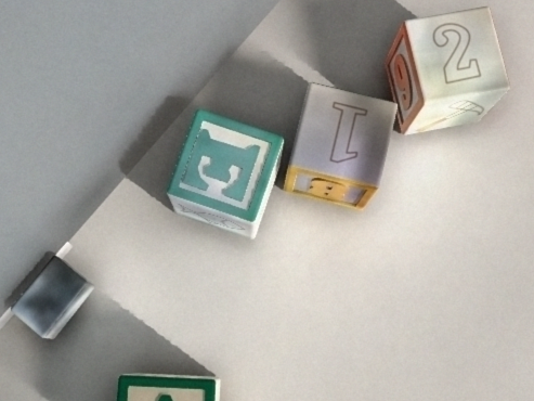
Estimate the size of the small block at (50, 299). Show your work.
True size ~ 2.4 cm
Edge pixels: (29, 327), (75, 269)
Size in pixels = sqrt((75 - 29)**2 + (327 - 269)**2) = 74 px
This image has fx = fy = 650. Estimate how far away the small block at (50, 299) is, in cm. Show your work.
Distance from the camera = focal length * true size / size in pixels = 650 * 2.4 / 74 = 21.1 cm
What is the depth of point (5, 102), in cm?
14.2
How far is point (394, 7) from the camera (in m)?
0.248
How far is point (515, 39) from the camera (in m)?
0.247
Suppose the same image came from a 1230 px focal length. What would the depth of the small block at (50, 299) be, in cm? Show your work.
Distance from the camera = focal length * true size / size in pixels = 1230 * 2.4 / 74 = 39.9 cm
